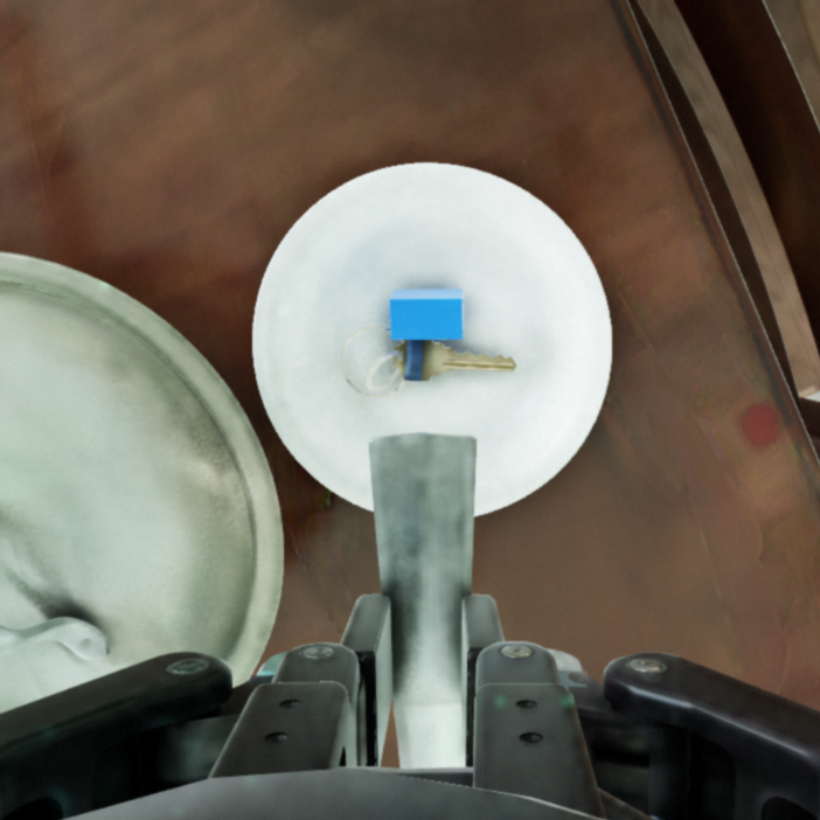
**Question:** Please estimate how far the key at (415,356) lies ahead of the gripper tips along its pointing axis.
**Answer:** Still 17.8 centimetres.

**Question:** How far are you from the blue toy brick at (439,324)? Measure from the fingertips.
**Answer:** Approximately 17.7 centimetres.

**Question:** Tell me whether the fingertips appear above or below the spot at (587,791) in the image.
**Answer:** The fingertips appear above the spot at (587,791) in the image.

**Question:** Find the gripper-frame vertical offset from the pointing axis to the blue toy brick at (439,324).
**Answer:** Go 7.2 centimetres up.

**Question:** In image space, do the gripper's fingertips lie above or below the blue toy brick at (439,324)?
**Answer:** In the image, the gripper's fingertips are below the blue toy brick at (439,324).

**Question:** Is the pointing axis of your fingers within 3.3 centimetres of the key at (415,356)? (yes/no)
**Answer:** No.

